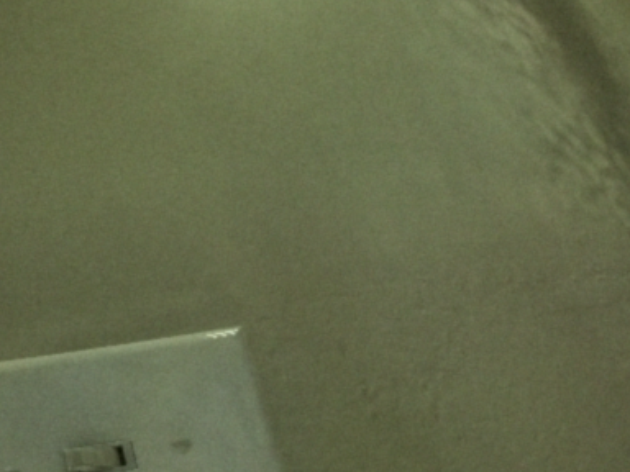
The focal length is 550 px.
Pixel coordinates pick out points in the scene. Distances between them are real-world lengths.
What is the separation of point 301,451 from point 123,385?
69 mm

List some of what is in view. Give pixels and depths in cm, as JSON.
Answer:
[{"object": "light switch toggle", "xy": [92, 462], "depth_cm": 15.3}]

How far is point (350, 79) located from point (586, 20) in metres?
0.379

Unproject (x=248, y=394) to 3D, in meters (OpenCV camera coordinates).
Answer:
(-0.024, 0.057, 0.190)

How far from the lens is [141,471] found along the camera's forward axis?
0.164 m

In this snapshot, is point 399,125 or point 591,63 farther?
point 591,63

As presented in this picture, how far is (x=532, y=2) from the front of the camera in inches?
19.18

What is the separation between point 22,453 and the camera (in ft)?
0.504

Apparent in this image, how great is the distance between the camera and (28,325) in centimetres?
18.2

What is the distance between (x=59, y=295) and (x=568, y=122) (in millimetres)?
362

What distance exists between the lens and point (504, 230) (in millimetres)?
288

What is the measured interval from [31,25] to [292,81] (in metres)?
0.153

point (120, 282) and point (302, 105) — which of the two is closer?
point (120, 282)

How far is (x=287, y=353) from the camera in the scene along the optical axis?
0.210 meters

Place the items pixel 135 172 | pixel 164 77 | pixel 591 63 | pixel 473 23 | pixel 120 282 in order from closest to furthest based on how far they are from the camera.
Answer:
pixel 120 282, pixel 135 172, pixel 164 77, pixel 473 23, pixel 591 63

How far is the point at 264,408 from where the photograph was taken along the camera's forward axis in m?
0.193

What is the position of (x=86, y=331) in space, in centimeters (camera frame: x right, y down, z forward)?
(-8.5, 3.5, 18.8)

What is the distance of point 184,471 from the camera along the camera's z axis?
6.66 inches
